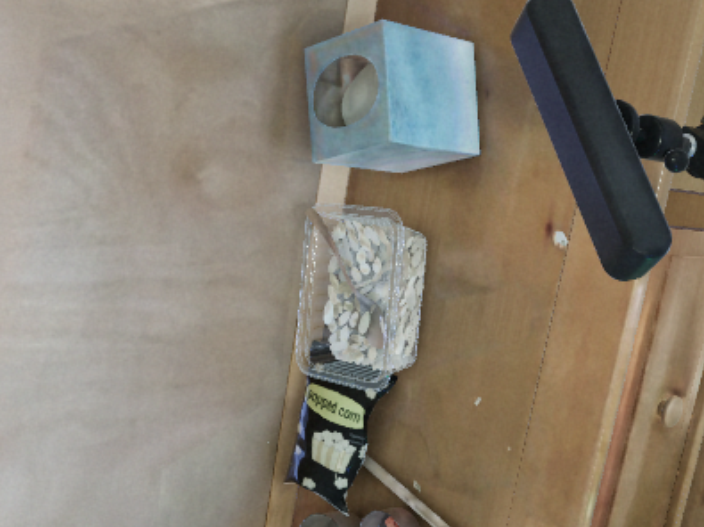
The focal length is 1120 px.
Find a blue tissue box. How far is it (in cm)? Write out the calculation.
Location: (378, 70)
Opposite edges: (308, 101), (475, 91)
Size in the image = sqrt((475 - 308)^2 + (101 - 91)^2) = 167 px
Real size: about 16.7 cm
Distance = focal length * real size / size in the image = 1120 * 16.7 / 167 = 112.0 cm
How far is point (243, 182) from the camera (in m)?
1.163
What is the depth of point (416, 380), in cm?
120.9
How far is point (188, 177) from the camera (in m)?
1.118
